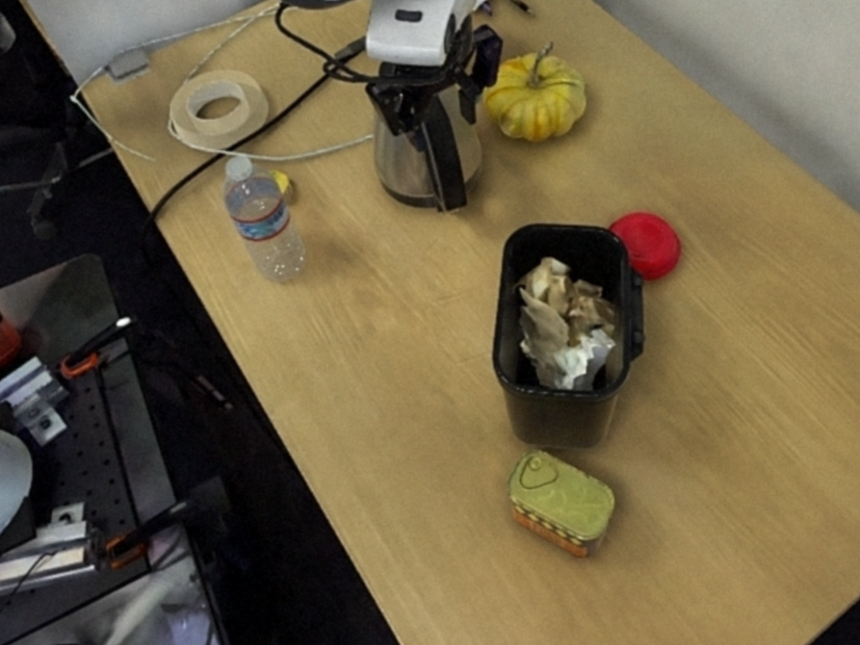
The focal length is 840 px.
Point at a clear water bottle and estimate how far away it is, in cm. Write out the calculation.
Pixel: (263, 200)
Edges: (240, 236), (289, 212)
Apparent size = sqrt((289 - 240)^2 + (236 - 212)^2) = 55 px
Physical size: about 6.2 cm
Depth = focal length * physical size / apparent size = 840 * 6.2 / 55 = 94.7 cm
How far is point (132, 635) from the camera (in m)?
0.854
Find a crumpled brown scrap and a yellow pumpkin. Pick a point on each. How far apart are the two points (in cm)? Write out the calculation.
Crumpled brown scrap: at (541, 336), depth: about 83.2 cm
Yellow pumpkin: at (544, 99), depth: about 112.0 cm
Difference across the image: about 28.4 cm
Depth difference = 112.0 - 83.2 = 28.8 cm
Total distance = sqrt(difference across the image^2 + depth difference^2) = sqrt(28.4^2 + 28.8^2) = 40.4 cm
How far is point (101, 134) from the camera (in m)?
2.184
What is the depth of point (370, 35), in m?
0.666
